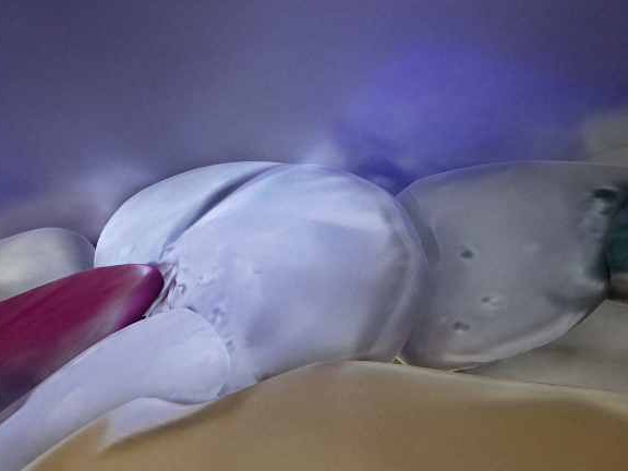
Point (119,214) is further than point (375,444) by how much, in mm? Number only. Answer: 303
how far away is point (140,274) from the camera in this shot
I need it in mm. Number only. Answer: 285
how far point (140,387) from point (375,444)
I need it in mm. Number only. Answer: 110
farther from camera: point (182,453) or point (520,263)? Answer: point (520,263)
